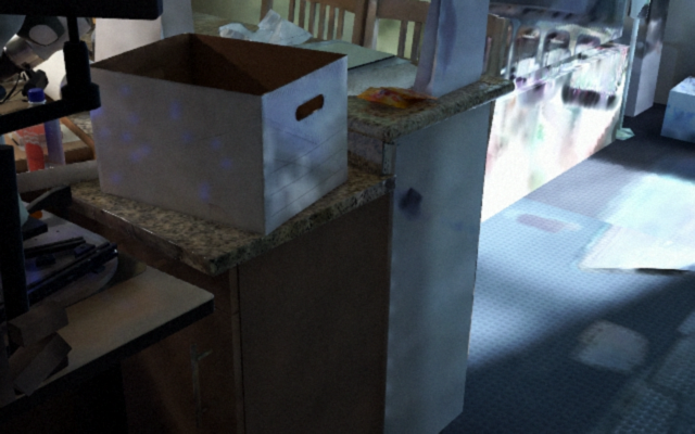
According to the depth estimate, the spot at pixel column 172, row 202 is 1.55 metres from the camera.
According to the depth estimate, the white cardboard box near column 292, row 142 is 1.47 metres from the camera.
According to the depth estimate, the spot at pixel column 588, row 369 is 2.57 metres from the camera.
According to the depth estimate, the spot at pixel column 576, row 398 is 2.44 metres from the camera.
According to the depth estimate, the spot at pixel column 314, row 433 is 1.81 metres from the camera.
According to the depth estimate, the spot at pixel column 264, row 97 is 1.37 metres from the camera.
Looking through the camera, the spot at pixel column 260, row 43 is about 1.69 metres away.
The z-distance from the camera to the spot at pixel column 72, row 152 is 1.77 metres.
